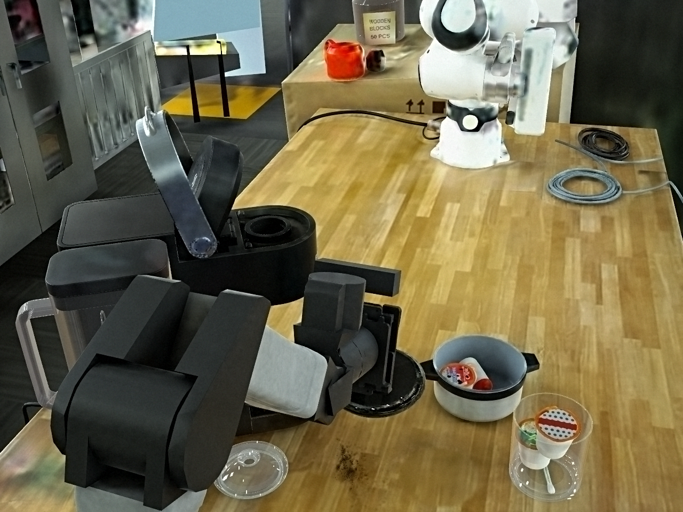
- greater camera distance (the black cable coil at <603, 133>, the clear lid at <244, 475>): the black cable coil
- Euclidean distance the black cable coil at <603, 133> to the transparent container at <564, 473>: 1.21 m
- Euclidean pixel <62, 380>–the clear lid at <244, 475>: 1.56 m
